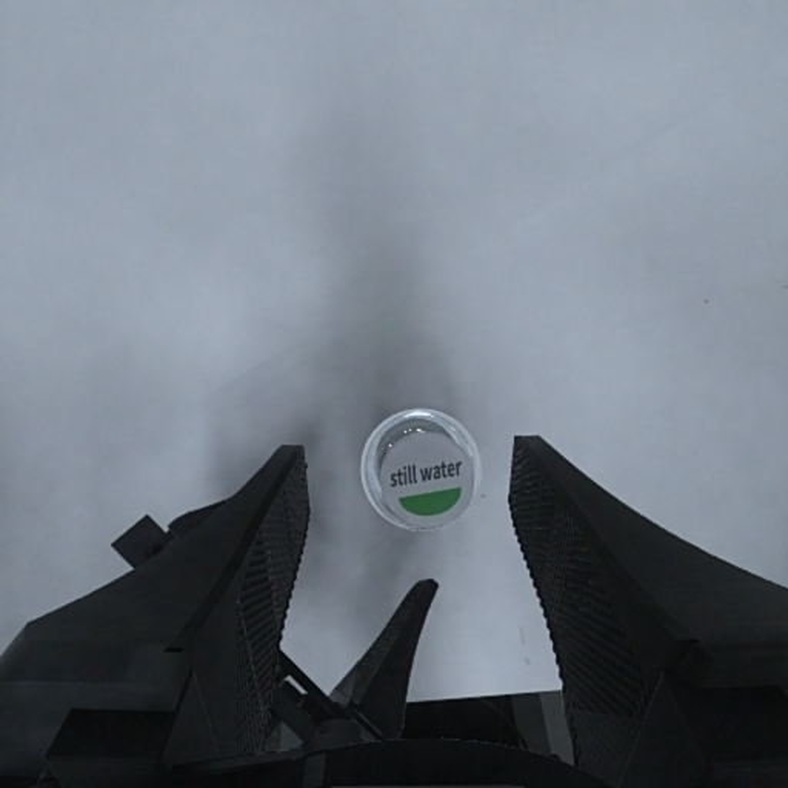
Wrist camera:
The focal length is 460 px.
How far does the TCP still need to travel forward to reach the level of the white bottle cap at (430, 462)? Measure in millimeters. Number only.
25
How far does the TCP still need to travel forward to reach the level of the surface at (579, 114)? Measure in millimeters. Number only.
315
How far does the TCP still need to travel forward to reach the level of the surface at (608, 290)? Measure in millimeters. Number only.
239
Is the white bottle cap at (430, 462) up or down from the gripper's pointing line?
down
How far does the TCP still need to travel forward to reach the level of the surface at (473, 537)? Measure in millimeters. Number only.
144
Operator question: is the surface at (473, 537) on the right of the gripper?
Yes.
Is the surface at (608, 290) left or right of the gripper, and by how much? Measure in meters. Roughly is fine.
0.15 to the right
